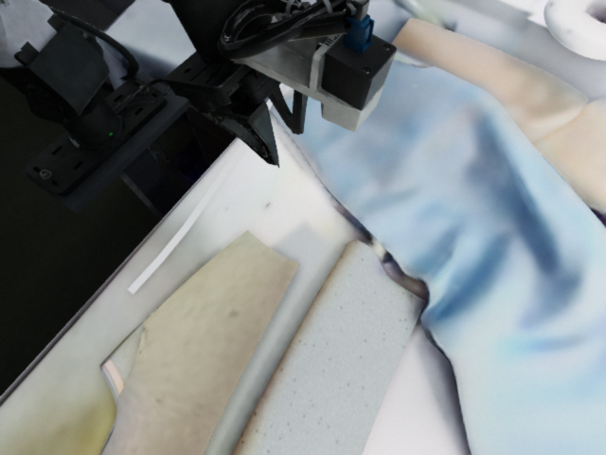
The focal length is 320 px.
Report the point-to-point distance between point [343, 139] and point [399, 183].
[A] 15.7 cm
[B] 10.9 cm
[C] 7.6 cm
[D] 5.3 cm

B

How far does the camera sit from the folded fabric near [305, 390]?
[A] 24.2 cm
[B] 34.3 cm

B

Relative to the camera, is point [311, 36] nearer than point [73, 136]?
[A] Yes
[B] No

A

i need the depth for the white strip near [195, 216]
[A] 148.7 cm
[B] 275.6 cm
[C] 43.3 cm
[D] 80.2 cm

C

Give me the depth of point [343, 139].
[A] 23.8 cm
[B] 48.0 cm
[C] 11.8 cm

B

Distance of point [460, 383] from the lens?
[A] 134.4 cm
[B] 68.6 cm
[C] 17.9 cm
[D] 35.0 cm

D

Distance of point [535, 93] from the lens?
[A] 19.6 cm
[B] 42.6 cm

B

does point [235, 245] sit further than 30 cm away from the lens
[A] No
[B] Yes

B

